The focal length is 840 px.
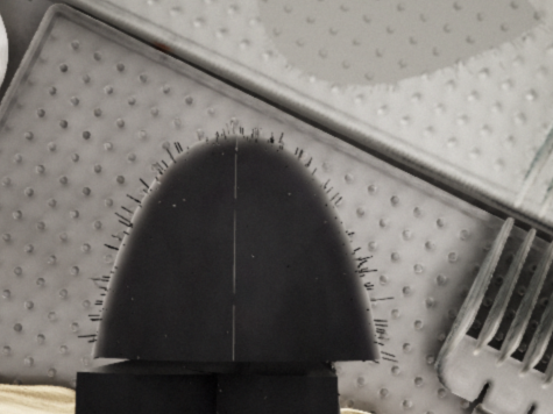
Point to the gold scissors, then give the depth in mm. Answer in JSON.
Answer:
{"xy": [18, 406], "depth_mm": 259}

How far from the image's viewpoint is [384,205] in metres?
0.27

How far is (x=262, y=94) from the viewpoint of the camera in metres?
0.27

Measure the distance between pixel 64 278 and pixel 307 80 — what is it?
11.0 centimetres

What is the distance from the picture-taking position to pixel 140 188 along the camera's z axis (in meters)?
0.27

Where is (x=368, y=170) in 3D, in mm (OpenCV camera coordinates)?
(29, -12, 267)

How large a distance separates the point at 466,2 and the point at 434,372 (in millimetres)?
178

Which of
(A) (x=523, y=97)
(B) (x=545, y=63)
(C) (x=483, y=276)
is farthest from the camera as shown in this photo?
(C) (x=483, y=276)

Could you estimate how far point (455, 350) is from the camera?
25.6cm

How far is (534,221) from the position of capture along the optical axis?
10.19 inches

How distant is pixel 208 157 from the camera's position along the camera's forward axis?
86mm

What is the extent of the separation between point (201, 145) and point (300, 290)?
0.77 inches

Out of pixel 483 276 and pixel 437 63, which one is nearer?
pixel 437 63

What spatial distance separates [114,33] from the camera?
0.27m

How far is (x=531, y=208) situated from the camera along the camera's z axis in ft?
0.78

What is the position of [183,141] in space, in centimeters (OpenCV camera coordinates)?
(-3.0, -2.1, 26.8)

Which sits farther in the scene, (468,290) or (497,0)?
(468,290)

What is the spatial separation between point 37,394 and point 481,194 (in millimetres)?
152
